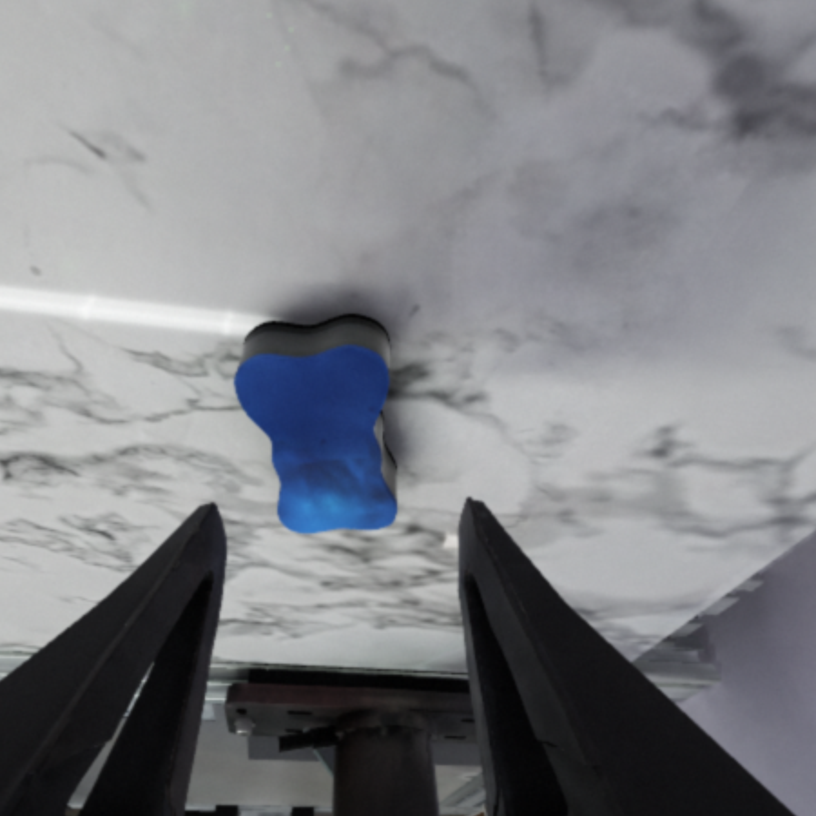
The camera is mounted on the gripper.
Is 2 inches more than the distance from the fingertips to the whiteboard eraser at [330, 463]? yes
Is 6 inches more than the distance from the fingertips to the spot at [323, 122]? yes
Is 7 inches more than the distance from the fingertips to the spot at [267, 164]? yes
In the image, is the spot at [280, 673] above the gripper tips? no
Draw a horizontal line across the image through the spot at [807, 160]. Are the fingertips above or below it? below
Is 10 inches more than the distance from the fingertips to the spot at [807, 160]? yes
